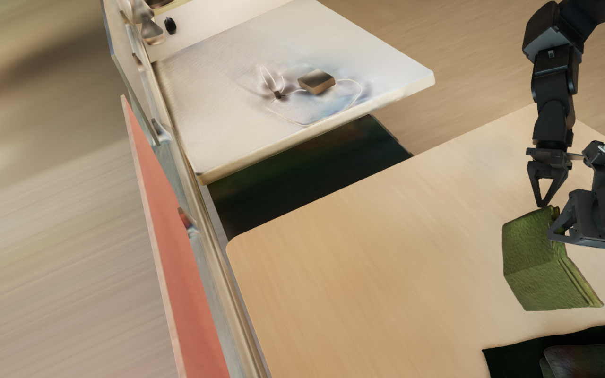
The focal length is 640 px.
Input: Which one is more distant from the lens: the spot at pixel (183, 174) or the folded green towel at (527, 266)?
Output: the spot at pixel (183, 174)
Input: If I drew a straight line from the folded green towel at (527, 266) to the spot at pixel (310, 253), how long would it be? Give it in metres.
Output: 0.55 meters
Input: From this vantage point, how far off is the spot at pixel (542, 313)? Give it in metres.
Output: 1.14 meters
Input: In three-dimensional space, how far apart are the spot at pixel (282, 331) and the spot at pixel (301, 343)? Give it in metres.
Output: 0.06 meters
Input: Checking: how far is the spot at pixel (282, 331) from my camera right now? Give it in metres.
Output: 1.28 meters
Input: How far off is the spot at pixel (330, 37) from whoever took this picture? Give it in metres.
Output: 2.32 meters
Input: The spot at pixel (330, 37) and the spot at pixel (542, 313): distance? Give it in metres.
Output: 1.44 meters
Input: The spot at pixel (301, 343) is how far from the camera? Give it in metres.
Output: 1.24 meters
